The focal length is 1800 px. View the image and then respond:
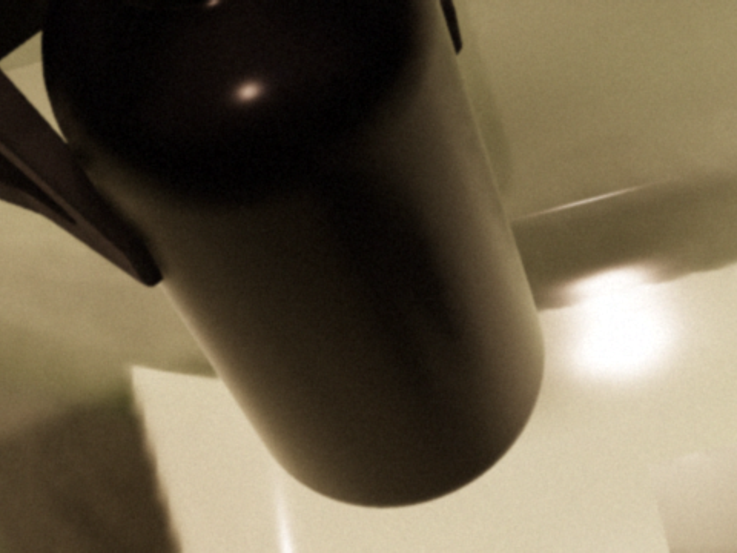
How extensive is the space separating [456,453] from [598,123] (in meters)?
0.36

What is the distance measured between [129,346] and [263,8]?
456 mm

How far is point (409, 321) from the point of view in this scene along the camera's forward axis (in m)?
0.29

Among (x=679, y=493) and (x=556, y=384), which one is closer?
(x=679, y=493)

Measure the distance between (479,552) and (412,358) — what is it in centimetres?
35.3

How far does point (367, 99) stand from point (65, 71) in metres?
0.04

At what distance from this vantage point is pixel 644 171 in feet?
2.25

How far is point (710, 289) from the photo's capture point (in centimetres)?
66.7

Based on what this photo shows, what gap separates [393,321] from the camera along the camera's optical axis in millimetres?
288

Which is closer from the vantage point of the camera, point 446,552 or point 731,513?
point 731,513

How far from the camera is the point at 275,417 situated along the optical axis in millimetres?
316

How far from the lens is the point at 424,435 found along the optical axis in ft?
1.05

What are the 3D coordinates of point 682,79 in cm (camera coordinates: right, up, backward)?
(11.6, 7.3, -66.2)

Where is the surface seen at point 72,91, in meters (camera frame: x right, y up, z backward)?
(-0.042, 0.026, -0.254)

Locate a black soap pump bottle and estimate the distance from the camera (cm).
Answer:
[271, 209], 25.4 cm

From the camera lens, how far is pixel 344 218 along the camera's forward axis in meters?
0.26

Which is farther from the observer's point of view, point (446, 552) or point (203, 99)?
point (446, 552)

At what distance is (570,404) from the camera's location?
659 mm
